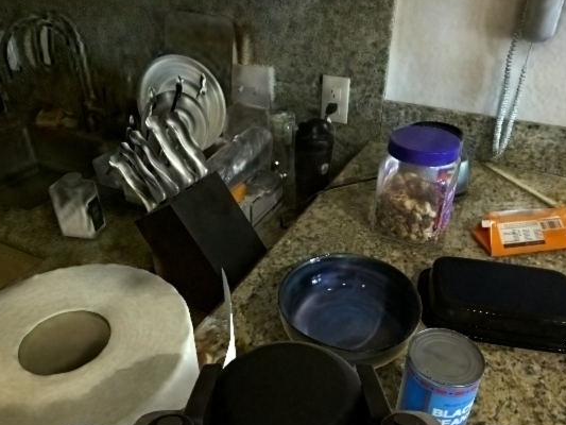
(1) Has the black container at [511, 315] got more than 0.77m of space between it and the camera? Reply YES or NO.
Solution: NO
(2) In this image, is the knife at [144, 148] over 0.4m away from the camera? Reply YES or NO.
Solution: YES
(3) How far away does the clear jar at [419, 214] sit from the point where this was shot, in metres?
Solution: 0.767
